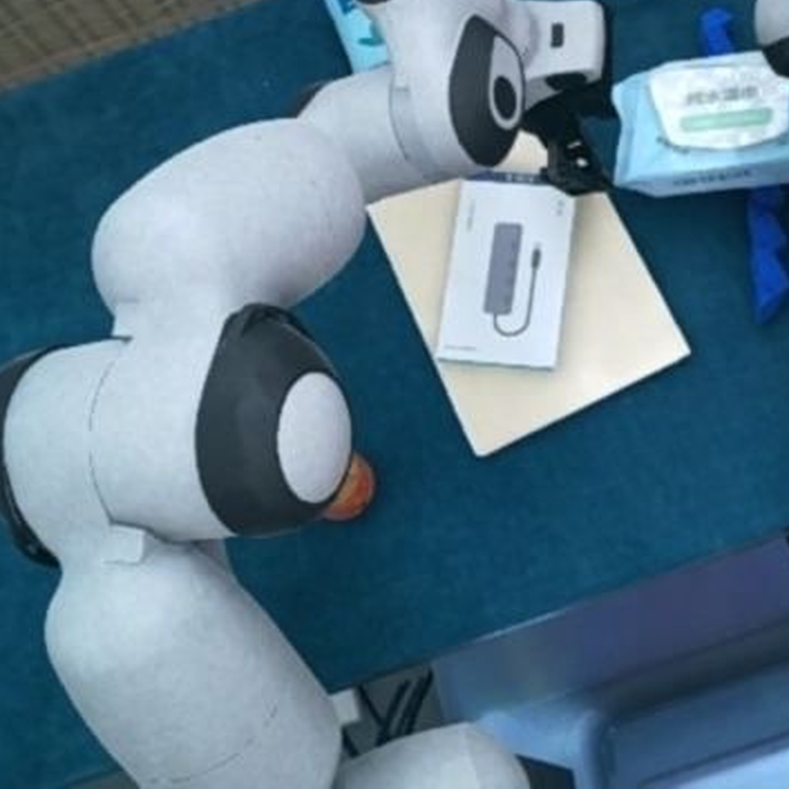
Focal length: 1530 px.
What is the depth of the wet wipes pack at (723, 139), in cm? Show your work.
True span: about 11.9 cm
Opposite edges: (714, 56), (729, 187)
Span in the image = sqrt((729 - 714)^2 + (187 - 56)^2) = 132 px
Distance = focal length * true span / span in the image = 1530 * 11.9 / 132 = 137.9 cm
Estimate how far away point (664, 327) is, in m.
1.40
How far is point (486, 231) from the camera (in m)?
1.44
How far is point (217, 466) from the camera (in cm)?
75.5
